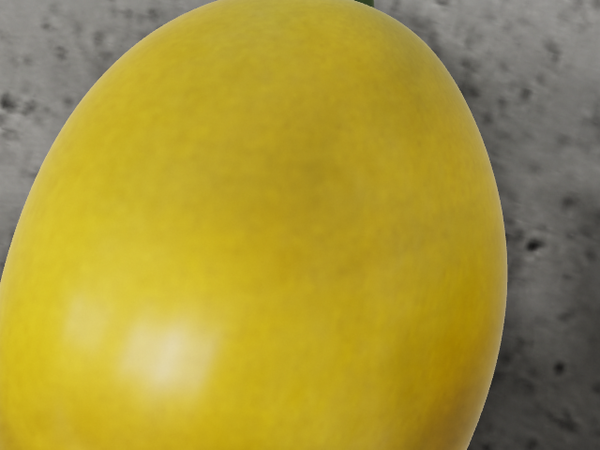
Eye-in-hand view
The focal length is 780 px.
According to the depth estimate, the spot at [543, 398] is 13.4 centimeters from the camera.
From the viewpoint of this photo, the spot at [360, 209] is 7.8 centimeters away.
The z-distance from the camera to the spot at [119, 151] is 7.9 centimeters.
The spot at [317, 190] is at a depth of 7.7 centimeters.
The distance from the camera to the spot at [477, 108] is 13.8 centimeters.
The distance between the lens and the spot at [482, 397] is 9.5 centimeters.
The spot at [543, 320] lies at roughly 13.5 centimeters from the camera.
